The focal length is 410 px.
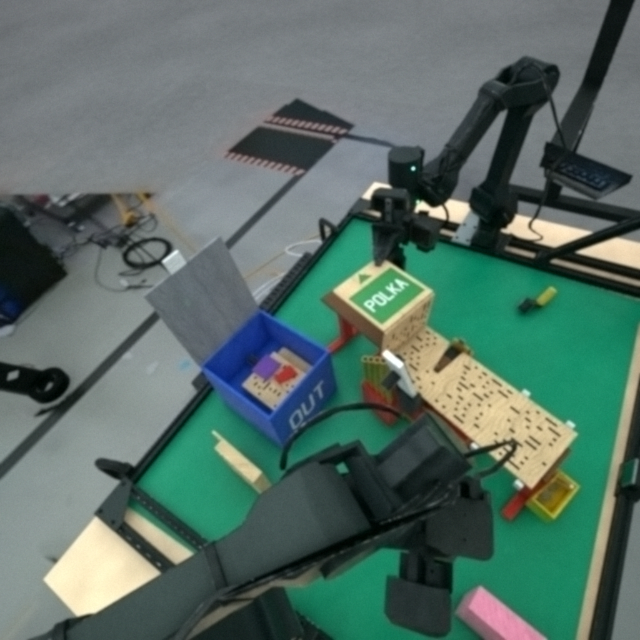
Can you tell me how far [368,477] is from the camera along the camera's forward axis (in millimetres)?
318

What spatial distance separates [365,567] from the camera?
0.632 m

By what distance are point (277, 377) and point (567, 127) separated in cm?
156.0

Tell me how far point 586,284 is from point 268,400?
2.467 ft

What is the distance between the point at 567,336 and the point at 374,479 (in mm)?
705

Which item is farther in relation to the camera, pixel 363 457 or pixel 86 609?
pixel 86 609

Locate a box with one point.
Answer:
(197, 284)

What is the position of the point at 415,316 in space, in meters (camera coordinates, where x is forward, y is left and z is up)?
(0.655, -0.154, 0.006)

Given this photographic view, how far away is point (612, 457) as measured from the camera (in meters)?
0.689

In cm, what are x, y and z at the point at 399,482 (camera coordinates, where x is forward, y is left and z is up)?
(31.5, -6.2, -12.5)

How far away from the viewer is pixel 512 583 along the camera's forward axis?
0.597 meters

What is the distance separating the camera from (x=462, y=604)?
55.5 cm

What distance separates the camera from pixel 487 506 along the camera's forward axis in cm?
36.2

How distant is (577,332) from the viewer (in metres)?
0.839

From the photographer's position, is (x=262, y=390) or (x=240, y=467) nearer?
(x=240, y=467)

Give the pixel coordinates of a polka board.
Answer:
(373, 299)

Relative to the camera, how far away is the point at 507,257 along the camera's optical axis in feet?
3.211

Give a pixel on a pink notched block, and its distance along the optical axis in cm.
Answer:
[490, 616], 47.7 cm

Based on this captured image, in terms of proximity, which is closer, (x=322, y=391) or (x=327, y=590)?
(x=327, y=590)
